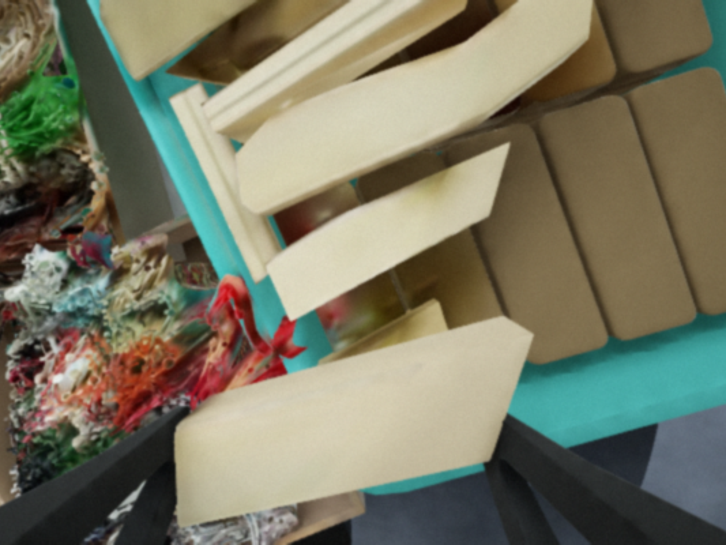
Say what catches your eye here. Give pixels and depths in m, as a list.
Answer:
- curved cream block [382, 102]: 0.139 m

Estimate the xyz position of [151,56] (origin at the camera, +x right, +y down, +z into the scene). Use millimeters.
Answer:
(-94, -96, 143)

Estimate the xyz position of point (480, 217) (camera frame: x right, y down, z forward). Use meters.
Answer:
(0.050, -0.024, 0.152)

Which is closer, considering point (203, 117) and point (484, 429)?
point (484, 429)

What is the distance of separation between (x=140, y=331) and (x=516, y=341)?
172mm

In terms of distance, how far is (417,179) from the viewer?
0.630ft

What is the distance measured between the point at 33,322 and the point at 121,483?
0.597 feet

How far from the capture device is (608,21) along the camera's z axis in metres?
0.191

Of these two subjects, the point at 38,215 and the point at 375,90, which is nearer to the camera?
the point at 375,90

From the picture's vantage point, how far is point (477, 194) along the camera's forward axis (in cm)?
15.1

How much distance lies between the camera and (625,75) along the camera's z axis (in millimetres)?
198

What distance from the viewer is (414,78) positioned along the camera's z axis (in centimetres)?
13.8

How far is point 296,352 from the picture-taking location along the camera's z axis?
18.2cm

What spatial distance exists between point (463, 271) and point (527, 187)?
0.190 ft

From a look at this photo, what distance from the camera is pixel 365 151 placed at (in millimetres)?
141

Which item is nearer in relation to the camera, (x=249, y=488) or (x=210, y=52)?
(x=249, y=488)

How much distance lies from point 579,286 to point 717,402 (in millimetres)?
89

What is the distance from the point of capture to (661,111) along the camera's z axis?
0.199m
